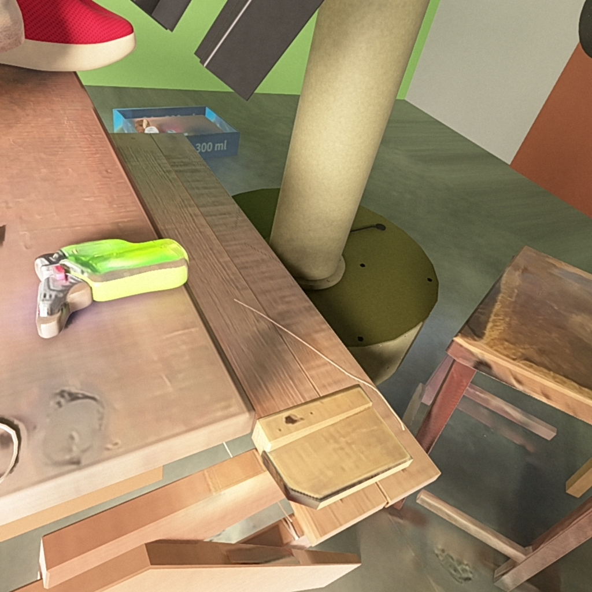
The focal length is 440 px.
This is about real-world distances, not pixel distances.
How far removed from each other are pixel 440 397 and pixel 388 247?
48.8 centimetres

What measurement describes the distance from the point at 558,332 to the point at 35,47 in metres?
0.766

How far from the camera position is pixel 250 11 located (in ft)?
0.496

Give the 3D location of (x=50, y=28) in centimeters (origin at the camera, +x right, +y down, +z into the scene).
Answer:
(-25.7, -28.1, 46.3)

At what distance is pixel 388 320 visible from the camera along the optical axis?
881mm

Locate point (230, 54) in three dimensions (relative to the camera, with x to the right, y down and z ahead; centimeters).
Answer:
(-2.3, -8.7, 15.9)

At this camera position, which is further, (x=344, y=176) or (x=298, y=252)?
(x=298, y=252)

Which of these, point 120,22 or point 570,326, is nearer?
point 120,22

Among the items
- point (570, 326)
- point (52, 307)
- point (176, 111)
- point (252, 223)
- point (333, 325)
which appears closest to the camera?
point (52, 307)

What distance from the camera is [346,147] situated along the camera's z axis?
28.46 inches

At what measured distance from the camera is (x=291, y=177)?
79.7 cm

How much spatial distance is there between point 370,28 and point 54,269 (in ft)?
1.864

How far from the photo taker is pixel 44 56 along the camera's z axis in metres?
0.469

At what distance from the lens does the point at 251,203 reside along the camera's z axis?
1.108m

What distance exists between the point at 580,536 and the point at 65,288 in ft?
2.688

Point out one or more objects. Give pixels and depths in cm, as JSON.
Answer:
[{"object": "chair", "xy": [517, 338], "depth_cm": 63.6}]

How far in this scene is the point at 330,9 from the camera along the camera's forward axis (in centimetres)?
62.6

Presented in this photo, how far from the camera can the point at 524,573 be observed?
0.814 m
